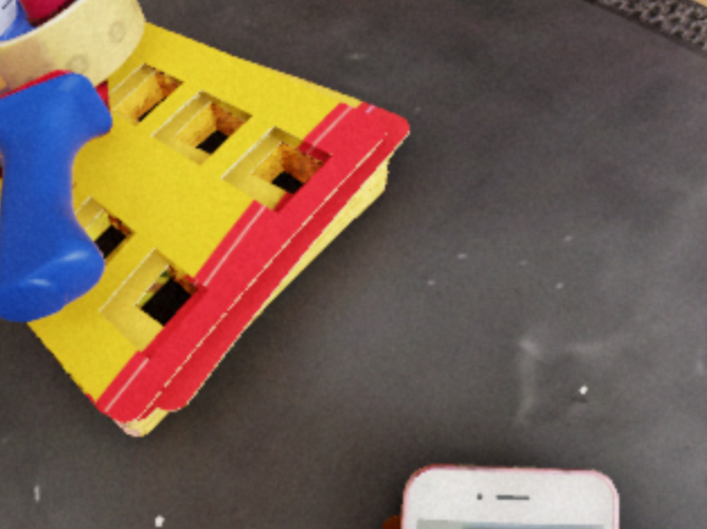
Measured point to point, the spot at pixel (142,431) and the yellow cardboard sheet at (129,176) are 11.6 centimetres apart.
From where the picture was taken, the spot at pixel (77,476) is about 21.9 centimetres away.
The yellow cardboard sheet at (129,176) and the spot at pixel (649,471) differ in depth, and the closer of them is the spot at pixel (649,471).
